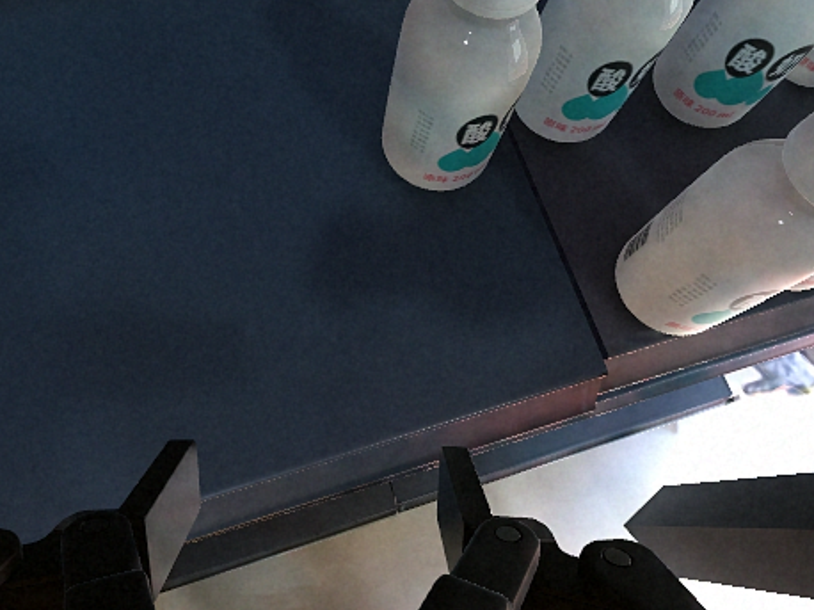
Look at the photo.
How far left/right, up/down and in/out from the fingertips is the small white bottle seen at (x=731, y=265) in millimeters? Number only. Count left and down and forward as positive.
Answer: [-156, -42, 86]
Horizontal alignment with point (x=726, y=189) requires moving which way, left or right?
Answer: right
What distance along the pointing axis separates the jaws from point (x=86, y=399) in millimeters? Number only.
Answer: 104
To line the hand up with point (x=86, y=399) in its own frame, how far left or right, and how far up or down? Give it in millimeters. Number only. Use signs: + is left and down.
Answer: [116, 23]
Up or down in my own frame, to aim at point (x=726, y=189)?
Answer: up
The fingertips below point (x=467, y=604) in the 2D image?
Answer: no
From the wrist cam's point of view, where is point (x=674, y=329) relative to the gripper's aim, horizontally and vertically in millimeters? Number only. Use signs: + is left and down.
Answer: [-163, -3]
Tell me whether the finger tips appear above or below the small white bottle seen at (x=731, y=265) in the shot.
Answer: below
